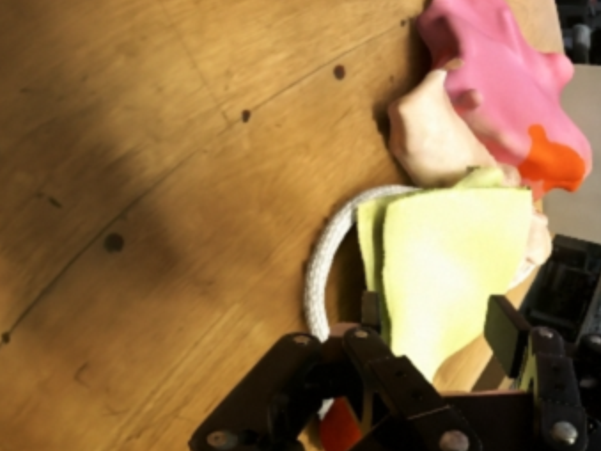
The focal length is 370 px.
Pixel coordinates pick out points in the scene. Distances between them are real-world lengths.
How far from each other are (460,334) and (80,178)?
282mm

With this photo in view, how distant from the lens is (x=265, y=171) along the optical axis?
0.200 metres

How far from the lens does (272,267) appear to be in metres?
0.213

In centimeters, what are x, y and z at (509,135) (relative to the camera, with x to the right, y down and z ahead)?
(14.3, -6.5, 22.5)

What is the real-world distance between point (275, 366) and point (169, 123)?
12.2 cm

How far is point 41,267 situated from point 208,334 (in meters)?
0.096

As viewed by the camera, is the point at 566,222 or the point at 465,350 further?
the point at 566,222

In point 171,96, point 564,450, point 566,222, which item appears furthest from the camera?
point 566,222

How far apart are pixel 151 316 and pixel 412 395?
0.458ft

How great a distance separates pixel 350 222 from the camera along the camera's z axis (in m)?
0.224

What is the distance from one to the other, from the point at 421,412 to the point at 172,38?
17.8 centimetres

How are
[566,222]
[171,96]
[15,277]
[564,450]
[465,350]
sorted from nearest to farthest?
[564,450] < [15,277] < [171,96] < [465,350] < [566,222]

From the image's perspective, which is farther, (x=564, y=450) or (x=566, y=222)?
(x=566, y=222)

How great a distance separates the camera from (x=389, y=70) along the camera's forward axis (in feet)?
0.790

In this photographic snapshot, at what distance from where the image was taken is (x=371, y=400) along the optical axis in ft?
0.297

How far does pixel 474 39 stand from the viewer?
0.218 metres

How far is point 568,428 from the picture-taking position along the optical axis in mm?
54

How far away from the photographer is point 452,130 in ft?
0.762

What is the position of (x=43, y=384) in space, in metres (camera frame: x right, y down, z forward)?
(-0.128, 0.072, 0.141)

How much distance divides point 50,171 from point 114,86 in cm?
4.5

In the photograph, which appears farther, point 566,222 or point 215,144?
point 566,222

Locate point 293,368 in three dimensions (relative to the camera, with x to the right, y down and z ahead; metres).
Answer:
(-0.003, 0.039, 0.097)

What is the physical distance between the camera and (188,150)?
17.2cm
